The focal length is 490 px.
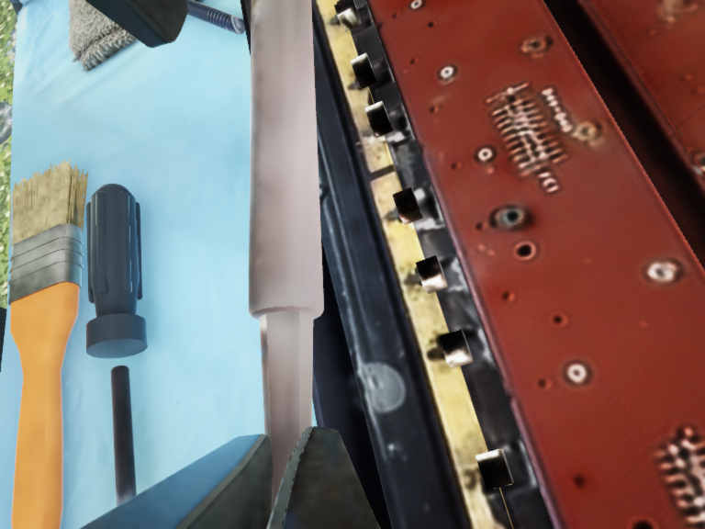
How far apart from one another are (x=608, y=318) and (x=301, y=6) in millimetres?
99

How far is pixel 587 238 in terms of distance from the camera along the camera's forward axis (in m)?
0.126

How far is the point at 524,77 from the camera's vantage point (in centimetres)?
14.9

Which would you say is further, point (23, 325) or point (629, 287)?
point (23, 325)

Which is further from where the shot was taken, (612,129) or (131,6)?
(612,129)

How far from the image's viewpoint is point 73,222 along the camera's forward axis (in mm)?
221

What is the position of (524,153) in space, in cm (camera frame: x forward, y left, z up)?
(14.0, -5.0, 3.2)

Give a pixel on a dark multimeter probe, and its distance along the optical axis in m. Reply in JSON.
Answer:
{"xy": [229, 25], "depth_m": 0.234}

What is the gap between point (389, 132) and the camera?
168 millimetres

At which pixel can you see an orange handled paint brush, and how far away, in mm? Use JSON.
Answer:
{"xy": [39, 327], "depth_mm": 201}

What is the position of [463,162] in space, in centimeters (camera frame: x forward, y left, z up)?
(14.6, -3.3, 3.1)

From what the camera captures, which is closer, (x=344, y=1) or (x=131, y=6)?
(x=131, y=6)

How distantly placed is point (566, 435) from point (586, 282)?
3.8cm

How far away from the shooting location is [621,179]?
129mm

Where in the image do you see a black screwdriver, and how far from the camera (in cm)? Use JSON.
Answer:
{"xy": [124, 245], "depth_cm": 19.5}

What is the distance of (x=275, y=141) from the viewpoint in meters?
0.085

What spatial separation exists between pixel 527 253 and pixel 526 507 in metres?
0.063

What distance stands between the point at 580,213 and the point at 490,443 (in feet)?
0.213

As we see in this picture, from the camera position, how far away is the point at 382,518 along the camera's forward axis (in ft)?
0.463

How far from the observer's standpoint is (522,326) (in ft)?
0.408
